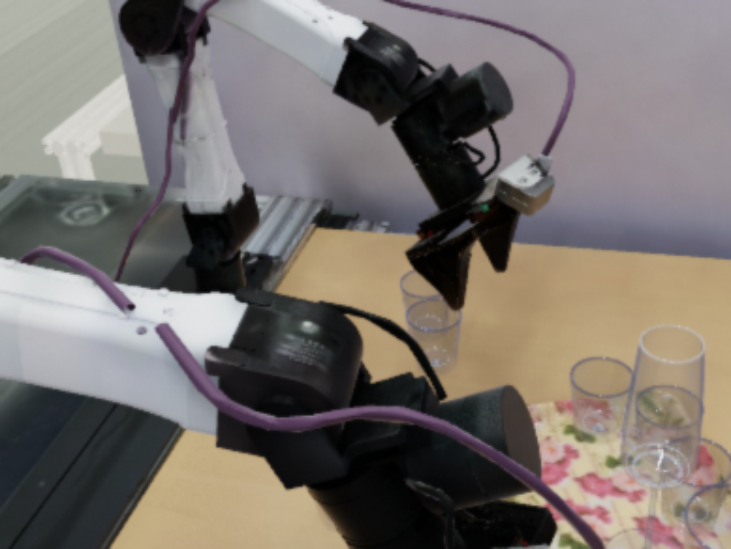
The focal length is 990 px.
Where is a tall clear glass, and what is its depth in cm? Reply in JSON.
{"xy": [653, 437], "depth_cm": 77.4}
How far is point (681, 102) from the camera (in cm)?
125.0
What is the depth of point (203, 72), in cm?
110.3
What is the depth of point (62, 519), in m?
0.990
